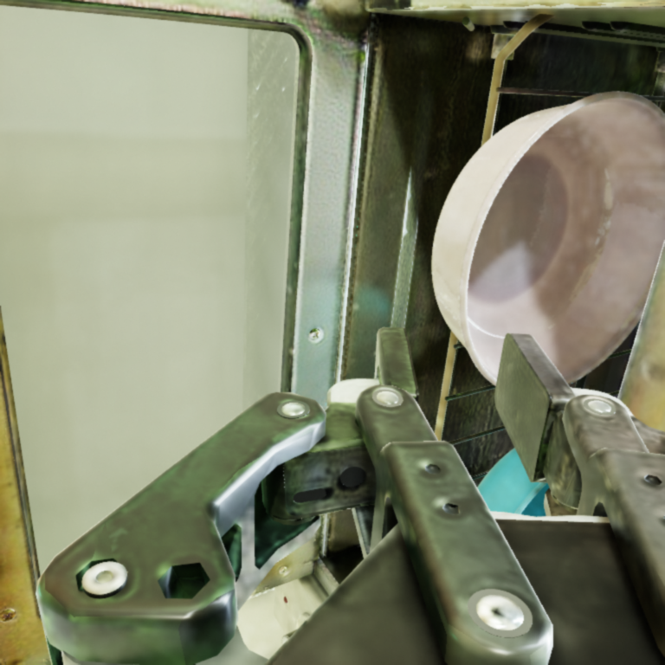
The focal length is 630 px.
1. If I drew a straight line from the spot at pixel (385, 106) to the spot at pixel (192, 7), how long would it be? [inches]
around 3.9 inches
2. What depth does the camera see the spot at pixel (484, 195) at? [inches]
around 8.1 inches
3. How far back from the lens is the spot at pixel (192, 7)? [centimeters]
around 24.4 centimeters
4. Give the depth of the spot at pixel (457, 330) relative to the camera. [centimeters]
around 23.3 centimeters
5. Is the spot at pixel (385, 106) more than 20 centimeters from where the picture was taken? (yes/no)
yes
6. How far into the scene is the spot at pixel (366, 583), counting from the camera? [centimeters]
around 8.2 centimeters
